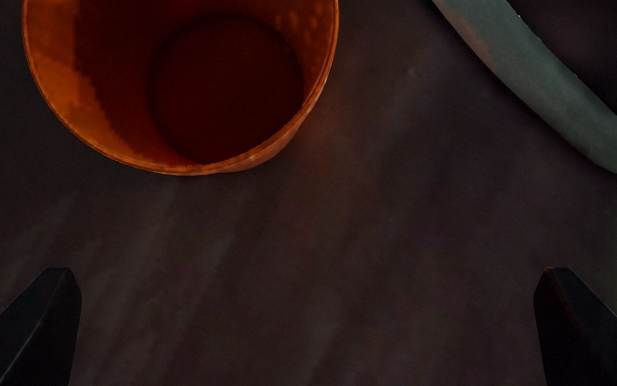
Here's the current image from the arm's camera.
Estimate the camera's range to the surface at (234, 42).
Roughly 23.0 centimetres from the viewpoint.
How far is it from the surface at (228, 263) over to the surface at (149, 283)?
Looks like 3.0 centimetres.
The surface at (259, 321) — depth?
22.7 centimetres or so.
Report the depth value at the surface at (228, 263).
About 22.8 centimetres.
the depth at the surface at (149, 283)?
Its depth is about 22.7 centimetres.
